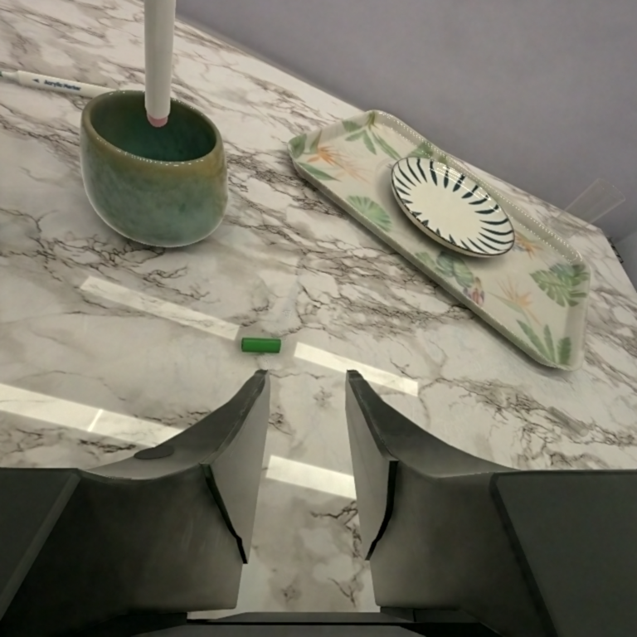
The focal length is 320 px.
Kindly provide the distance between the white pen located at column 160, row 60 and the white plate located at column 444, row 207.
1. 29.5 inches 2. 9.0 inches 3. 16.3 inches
3
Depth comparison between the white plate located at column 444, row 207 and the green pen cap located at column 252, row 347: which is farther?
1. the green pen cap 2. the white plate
2
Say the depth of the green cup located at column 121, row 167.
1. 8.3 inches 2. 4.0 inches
1
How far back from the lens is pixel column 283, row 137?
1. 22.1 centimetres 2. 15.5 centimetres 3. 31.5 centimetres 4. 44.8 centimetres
4
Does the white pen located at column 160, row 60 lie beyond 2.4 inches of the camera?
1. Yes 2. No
1
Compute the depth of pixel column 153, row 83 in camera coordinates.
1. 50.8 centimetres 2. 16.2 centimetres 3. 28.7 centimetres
2
